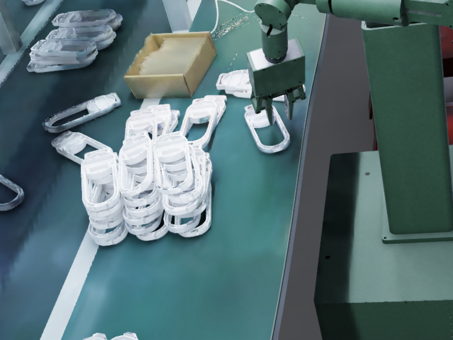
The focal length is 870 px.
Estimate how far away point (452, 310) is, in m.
1.83
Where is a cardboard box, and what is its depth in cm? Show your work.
Location: (182, 66)
Opposite edges: (130, 65), (212, 64)
Apparent size = √((212 − 130)² + (65 − 64)²) = 82 px
Real size ≈ 18.1 cm
Depth = focal length × real size ÷ apparent size = 870 × 18.1 ÷ 82 = 192.0 cm
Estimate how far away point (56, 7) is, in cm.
239.1
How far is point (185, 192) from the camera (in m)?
1.55
